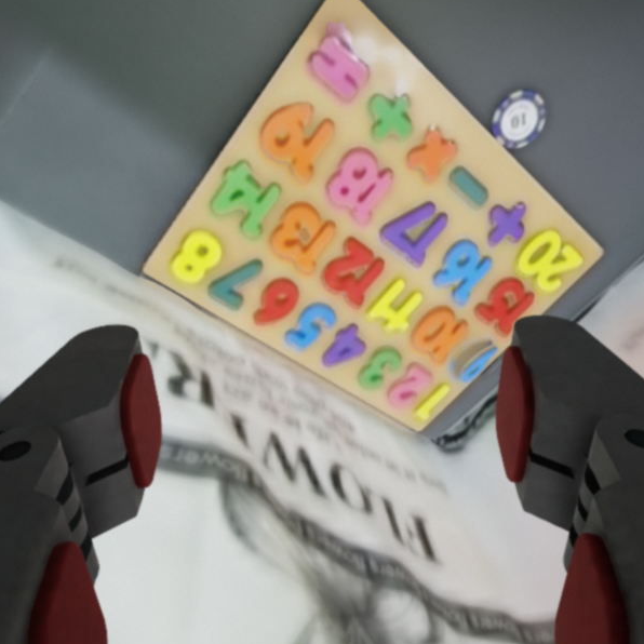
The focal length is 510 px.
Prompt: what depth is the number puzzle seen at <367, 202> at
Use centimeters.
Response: approx. 37.0 cm

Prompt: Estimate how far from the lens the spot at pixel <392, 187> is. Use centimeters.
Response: approx. 37.1 cm

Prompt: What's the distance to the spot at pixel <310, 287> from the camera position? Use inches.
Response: approx. 15.8 in

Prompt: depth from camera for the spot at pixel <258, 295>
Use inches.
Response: approx. 15.6 in

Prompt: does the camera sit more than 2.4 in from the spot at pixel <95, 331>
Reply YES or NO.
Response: YES

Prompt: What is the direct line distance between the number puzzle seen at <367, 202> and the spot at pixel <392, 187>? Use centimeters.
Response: approx. 2.1 cm

